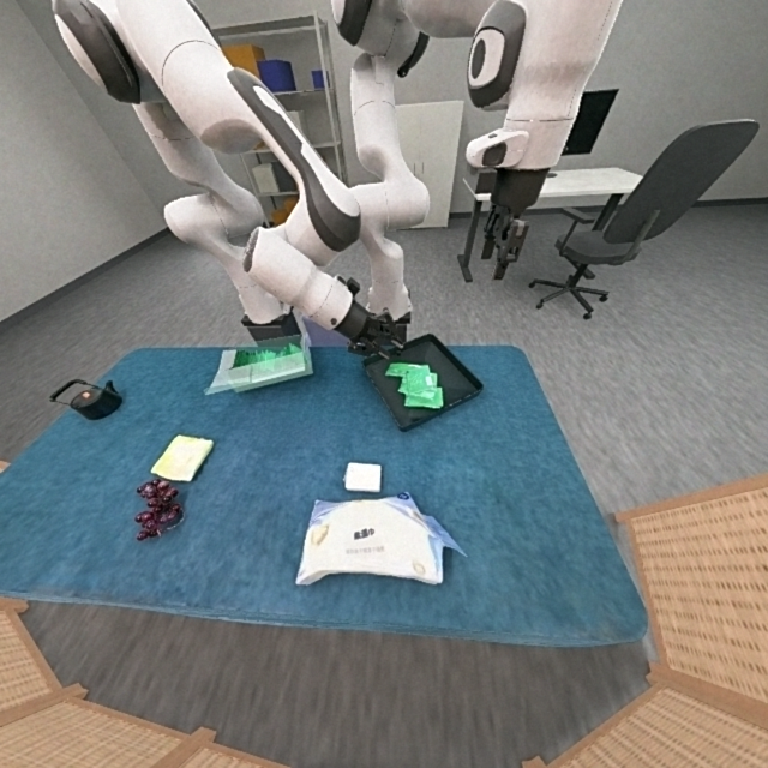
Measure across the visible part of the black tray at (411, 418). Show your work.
Physical size ≈ 27.1 cm
Edge pixels: (380, 397), (458, 358)
Size in pixels = √((458 - 380)² + (397 - 358)²) = 87 px
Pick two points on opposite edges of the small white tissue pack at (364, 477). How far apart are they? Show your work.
Physical size ≈ 8.0 cm
Edge pixels: (344, 476), (380, 478)
Size in pixels = √((380 - 344)² + (478 - 476)²) = 36 px
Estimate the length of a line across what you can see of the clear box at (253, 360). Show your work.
Physical size ≈ 13.9 cm
Edge pixels: (249, 343), (260, 386)
Size in pixels = √((260 - 249)² + (386 - 343)²) = 44 px
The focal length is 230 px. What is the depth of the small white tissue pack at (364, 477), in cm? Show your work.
Distance from the camera = focal length · physical size / size in pixels = 230 · 8.0 / 36 = 51.1 cm
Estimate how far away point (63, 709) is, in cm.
74.1
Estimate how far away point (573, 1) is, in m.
0.235
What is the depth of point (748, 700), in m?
0.574
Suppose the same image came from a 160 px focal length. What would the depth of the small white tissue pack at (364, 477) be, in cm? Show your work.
Distance from the camera = focal length · physical size / size in pixels = 160 · 8.0 / 36 = 35.6 cm
